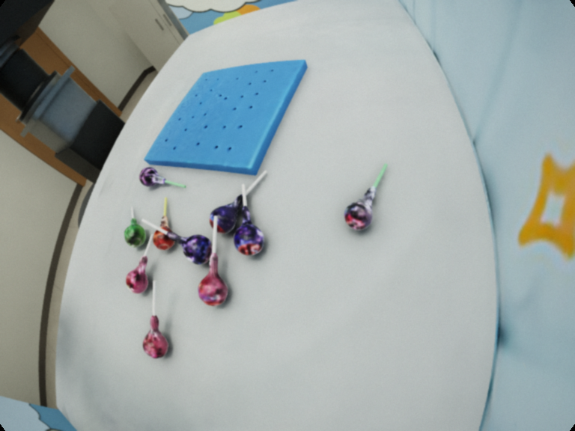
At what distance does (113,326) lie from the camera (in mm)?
237

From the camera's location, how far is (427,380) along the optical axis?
0.136m

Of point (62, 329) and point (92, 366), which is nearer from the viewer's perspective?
point (92, 366)

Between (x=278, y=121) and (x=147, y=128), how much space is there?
278 millimetres

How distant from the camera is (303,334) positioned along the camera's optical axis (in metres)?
0.180

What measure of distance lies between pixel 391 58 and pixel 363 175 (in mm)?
210

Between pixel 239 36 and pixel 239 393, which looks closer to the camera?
pixel 239 393

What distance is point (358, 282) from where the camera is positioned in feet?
0.607

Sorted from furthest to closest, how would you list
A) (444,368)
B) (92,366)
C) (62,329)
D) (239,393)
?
1. (62,329)
2. (92,366)
3. (239,393)
4. (444,368)

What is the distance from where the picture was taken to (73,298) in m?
0.284

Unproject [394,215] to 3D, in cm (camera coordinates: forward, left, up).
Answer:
(19.7, -9.3, 0.0)

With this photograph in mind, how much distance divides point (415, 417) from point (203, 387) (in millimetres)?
187

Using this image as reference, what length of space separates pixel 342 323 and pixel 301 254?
0.068 meters

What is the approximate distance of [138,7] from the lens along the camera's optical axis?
1.299m

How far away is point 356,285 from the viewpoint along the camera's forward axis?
0.185 m

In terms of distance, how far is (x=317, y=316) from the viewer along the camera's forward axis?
0.603 feet

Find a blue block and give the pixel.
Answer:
[213, 120]

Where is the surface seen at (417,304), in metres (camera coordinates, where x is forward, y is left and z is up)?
(0.163, -0.101, -0.069)

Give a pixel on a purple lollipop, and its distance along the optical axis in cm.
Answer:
[201, 246], 21.4 cm

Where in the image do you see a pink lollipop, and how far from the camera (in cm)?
[157, 349], 18.7 cm
